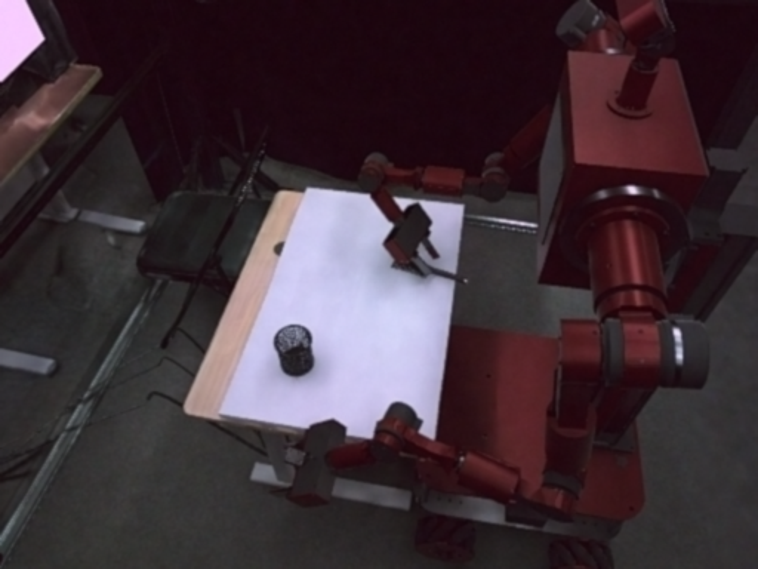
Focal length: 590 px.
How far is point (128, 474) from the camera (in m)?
1.927
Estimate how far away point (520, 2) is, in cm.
204.9
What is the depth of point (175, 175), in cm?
267.6
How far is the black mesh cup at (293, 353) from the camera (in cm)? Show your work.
True size ≈ 12.4 cm
Edges: (291, 324), (295, 376)
Size in the image = √((295 − 291)² + (376 − 324)²) = 52 px
Distance = focal length × true size / size in the image = 590 × 12.4 / 52 = 140.7 cm
